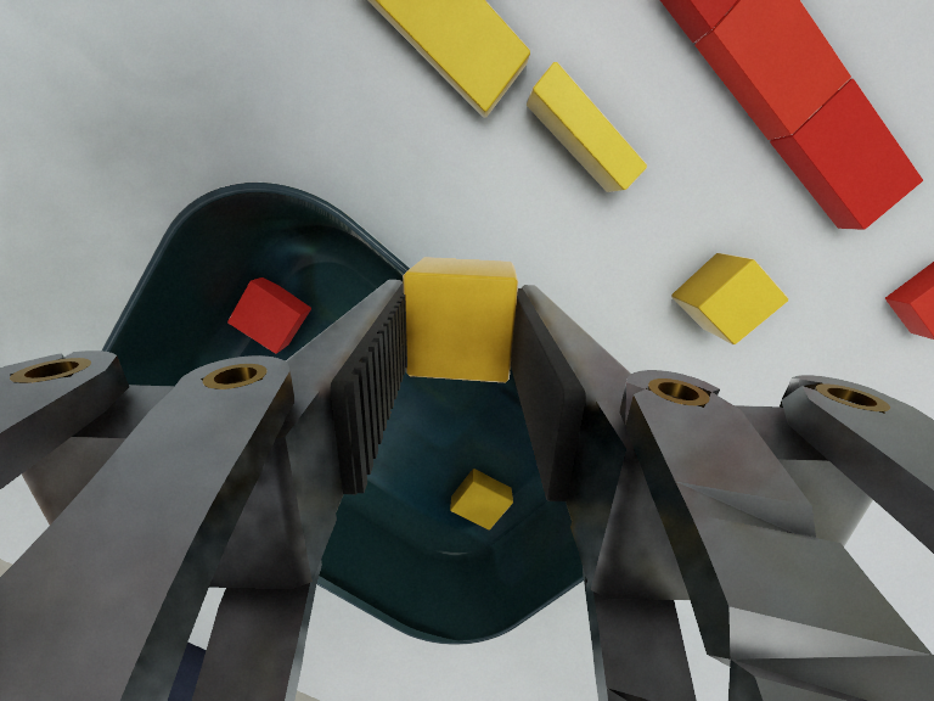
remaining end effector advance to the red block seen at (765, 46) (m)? ~0.073 m
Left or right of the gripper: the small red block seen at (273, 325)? left
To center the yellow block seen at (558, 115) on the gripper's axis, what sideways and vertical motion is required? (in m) right 0.039 m; up 0.064 m
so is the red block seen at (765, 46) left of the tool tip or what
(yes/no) no
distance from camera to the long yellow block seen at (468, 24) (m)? ~0.144 m
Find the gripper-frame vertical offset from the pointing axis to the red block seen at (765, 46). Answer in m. up 0.088 m
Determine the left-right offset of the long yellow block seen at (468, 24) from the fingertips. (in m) right 0.003 m
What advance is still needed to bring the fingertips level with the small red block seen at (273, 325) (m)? ~0.071 m
